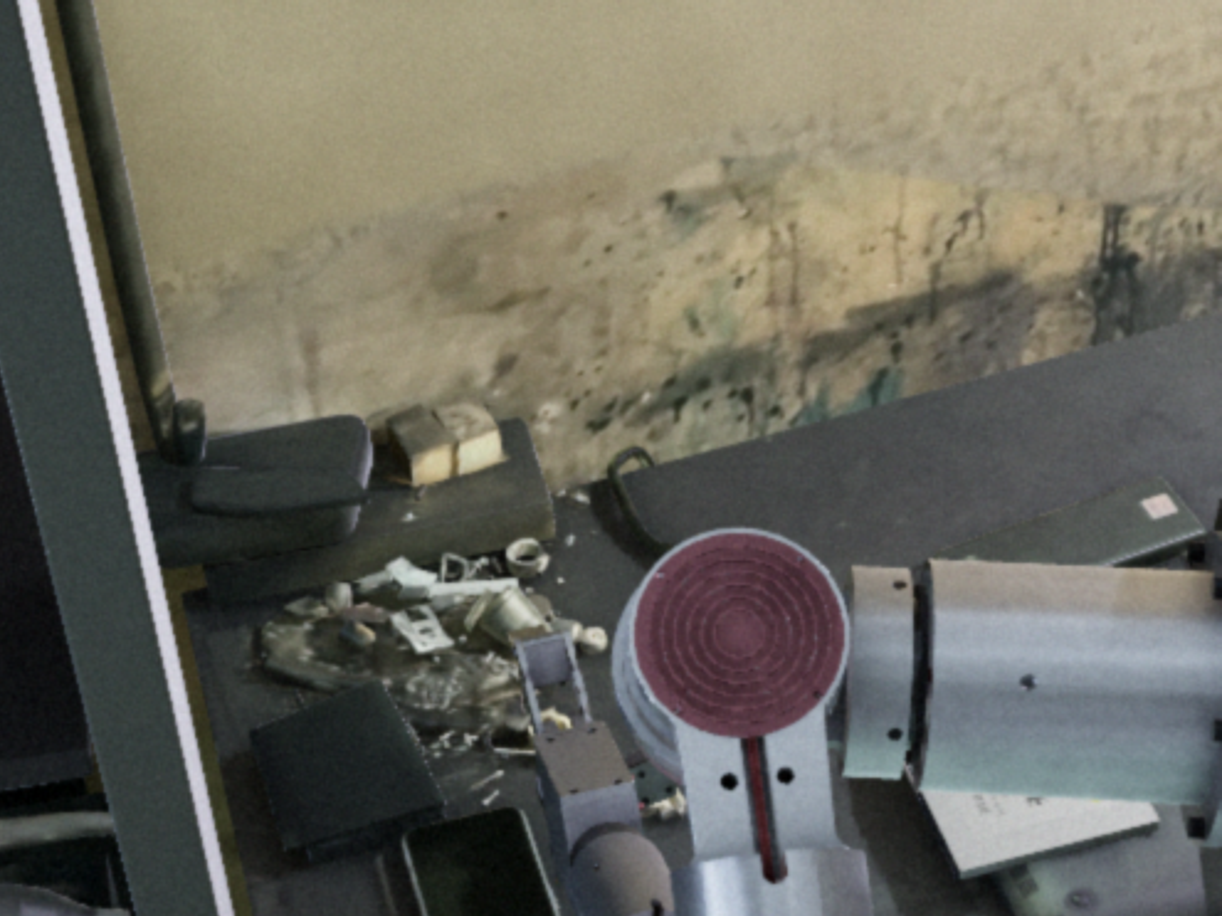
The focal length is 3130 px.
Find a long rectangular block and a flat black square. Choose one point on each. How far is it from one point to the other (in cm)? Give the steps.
Long rectangular block: pixel (522, 497), depth ≈ 210.8 cm
Flat black square: pixel (354, 774), depth ≈ 196.9 cm
Gap in the image plane ≈ 21.3 cm
Depth gap = 210.8 − 196.9 = 13.9 cm
Total distance = √(gap in the image plane² + depth gap²) = √(21.3² + 13.9²) = 25.4 cm
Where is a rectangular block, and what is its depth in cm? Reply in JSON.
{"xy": [428, 460], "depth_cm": 212.3}
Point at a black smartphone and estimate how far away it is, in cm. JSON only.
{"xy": [504, 887], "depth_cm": 190.2}
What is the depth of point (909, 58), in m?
2.048
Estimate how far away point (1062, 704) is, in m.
1.329
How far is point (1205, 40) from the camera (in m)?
2.094
